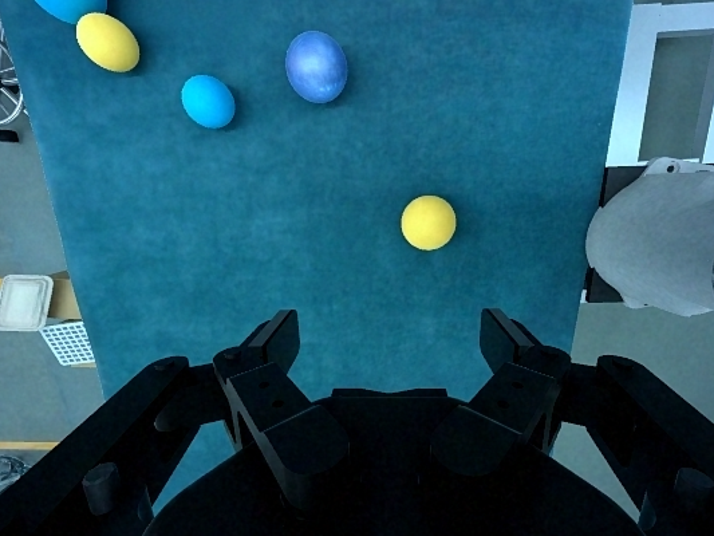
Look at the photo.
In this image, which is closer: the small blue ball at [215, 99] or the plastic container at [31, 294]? The small blue ball
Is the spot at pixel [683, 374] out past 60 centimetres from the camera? Yes
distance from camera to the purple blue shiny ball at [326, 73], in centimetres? 30.1 centimetres
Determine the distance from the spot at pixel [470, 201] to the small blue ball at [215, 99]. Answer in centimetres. 30.3 centimetres
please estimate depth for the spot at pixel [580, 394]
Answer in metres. 0.086 metres
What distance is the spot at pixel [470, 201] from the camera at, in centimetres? 37.1 centimetres
